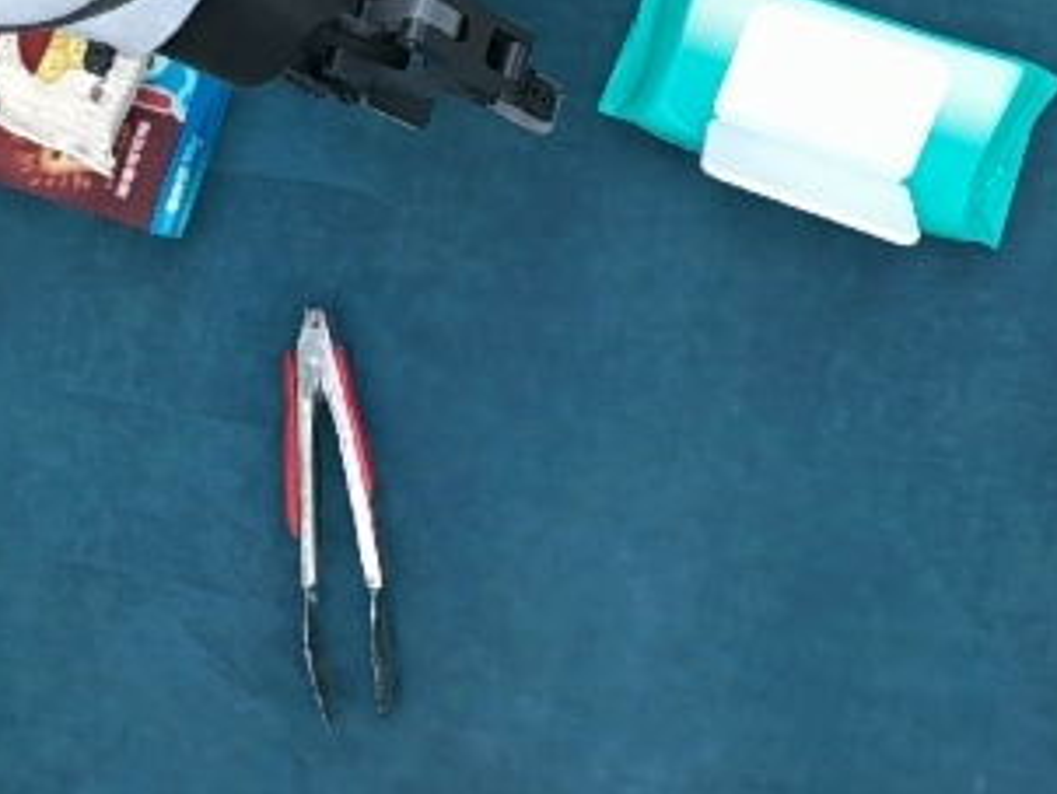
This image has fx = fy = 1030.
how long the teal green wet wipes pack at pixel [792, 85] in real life Looks like 20.4 centimetres.
